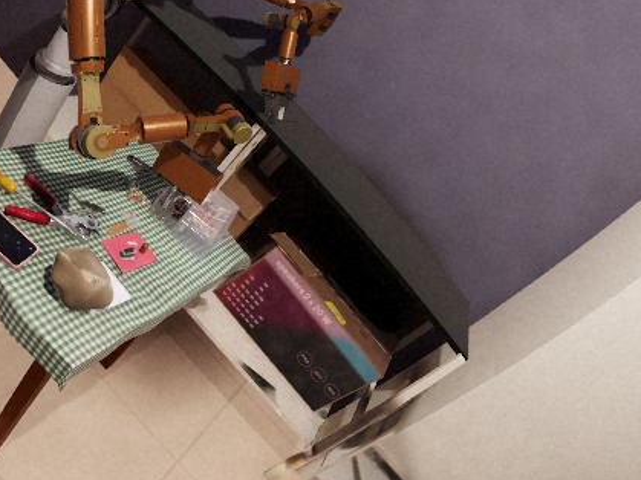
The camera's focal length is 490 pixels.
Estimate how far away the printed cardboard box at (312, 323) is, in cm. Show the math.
Physical size ≈ 61.4 cm
Endpoints: (258, 258), (365, 386)
Apparent size = √((365 - 258)² + (386 - 258)²) = 167 px
Depth = focal length · physical size / apparent size = 490 · 61.4 / 167 = 180.2 cm
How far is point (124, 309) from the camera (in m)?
0.97
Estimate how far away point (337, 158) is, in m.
1.74
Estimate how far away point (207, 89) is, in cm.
197.6
